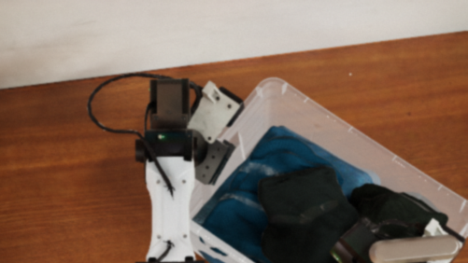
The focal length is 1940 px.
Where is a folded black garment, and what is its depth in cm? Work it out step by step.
Location: (304, 216)
Edge pixels: (268, 220), (358, 214)
Apparent size = √((358 − 268)² + (220 − 214)²) = 90 px
Real size ≈ 13.6 cm
Depth = focal length × real size ÷ apparent size = 1940 × 13.6 ÷ 90 = 293.2 cm
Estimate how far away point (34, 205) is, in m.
2.975
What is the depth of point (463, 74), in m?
3.060
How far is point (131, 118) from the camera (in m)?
3.035
